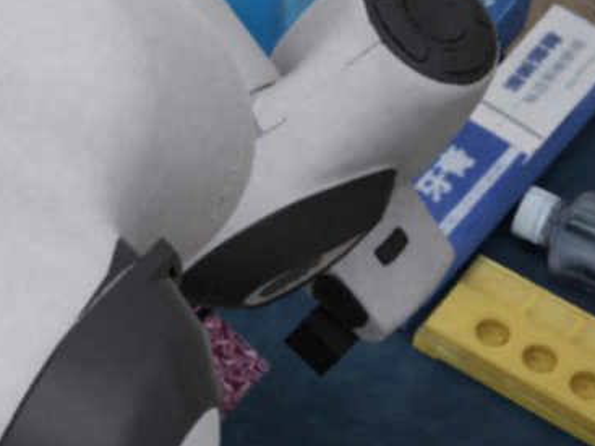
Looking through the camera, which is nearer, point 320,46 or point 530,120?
point 320,46

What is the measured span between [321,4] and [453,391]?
462mm

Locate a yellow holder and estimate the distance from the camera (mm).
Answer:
(547, 354), 1457 mm

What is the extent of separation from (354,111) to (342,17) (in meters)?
0.041

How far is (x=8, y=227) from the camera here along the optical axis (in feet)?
2.124

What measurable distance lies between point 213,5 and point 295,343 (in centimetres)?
20.4

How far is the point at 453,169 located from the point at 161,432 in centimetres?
89.8

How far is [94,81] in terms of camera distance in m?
0.683

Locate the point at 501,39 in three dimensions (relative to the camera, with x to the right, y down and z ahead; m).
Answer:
(0.134, -0.121, 1.606)

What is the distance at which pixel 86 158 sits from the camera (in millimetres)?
683

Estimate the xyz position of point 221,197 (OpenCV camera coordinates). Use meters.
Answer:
(-0.024, -0.008, 0.777)

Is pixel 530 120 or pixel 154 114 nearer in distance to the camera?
pixel 154 114

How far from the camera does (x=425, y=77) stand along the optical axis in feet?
3.320

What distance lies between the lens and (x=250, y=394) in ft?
4.724

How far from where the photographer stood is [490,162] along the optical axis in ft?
4.956

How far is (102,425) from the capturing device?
61.1 cm

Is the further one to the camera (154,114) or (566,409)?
(566,409)

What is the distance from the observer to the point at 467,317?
146.0cm
